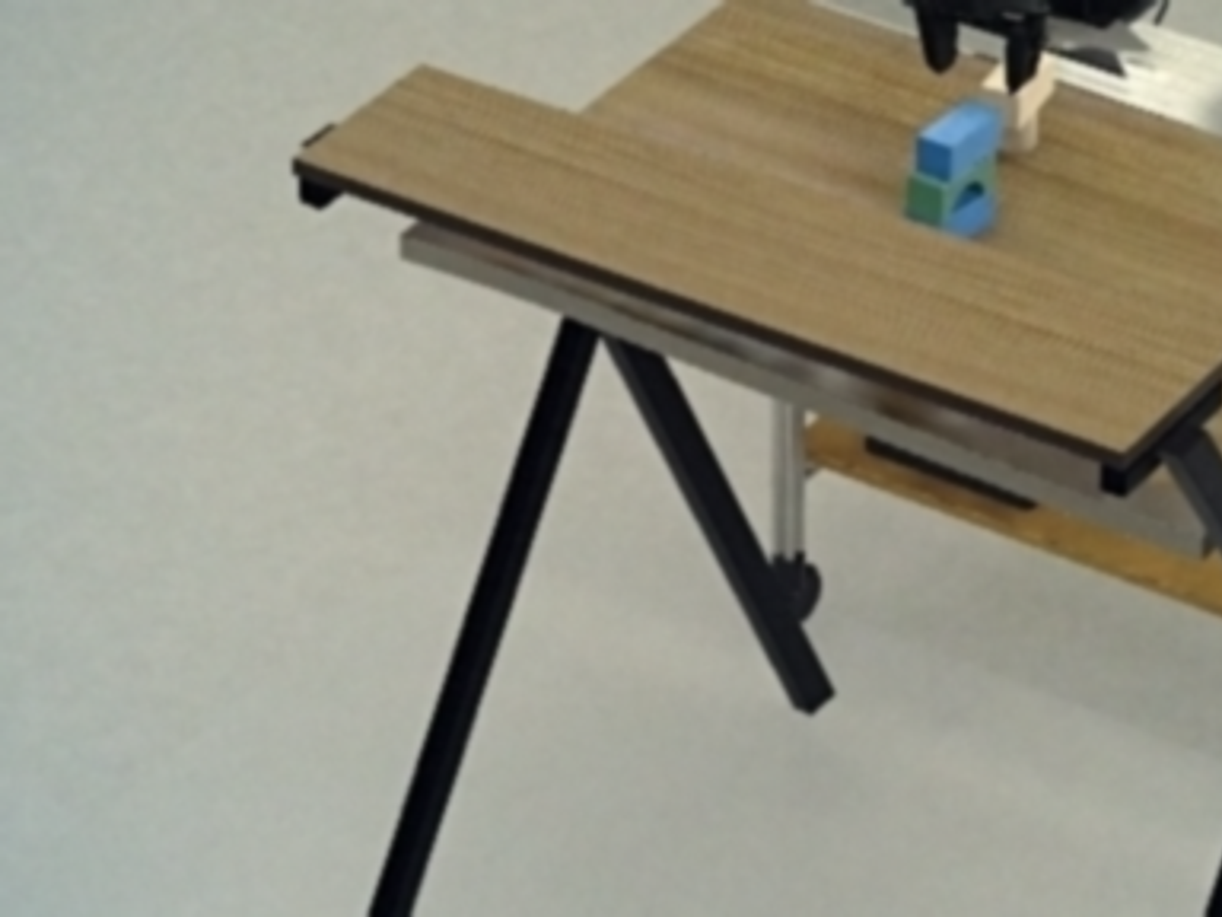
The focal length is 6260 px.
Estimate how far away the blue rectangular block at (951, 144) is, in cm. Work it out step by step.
Physical size ~ 7.0 cm
Edges: (916, 171), (999, 111)
Size in pixels = sqrt((999 - 916)**2 + (171 - 111)**2) = 102 px
Depth = focal length * physical size / size in pixels = 6260 * 7.0 / 102 = 429.6 cm
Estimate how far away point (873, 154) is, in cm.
437.4
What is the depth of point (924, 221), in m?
4.254
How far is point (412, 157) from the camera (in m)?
4.113
